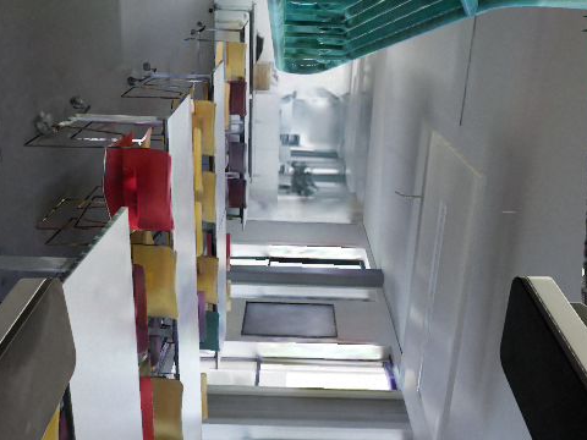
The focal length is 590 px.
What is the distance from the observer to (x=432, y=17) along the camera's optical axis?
388mm

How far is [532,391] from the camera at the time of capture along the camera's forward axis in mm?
101

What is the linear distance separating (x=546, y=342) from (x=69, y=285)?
188.4 centimetres

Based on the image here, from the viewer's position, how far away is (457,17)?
35.7cm

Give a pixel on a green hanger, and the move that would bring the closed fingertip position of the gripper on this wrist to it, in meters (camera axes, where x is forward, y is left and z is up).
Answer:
[483, 6], offset (0.209, -0.109, 0.135)

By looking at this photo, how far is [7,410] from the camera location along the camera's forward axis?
3.61 inches

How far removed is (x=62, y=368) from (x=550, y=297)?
90mm

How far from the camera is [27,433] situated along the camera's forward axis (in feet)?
0.321

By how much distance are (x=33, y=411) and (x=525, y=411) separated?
0.085m

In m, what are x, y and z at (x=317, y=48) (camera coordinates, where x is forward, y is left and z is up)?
(0.494, -0.020, 0.144)

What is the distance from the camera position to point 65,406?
74.20 inches

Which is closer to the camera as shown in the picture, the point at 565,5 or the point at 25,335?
the point at 25,335

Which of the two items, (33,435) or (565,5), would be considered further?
(565,5)

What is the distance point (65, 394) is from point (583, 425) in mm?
2007

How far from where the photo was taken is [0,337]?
3.69 inches

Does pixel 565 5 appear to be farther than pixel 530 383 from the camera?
Yes

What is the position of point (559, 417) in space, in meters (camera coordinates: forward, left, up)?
(0.090, -0.041, -0.030)

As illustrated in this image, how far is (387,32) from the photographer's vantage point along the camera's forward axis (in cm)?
43.1
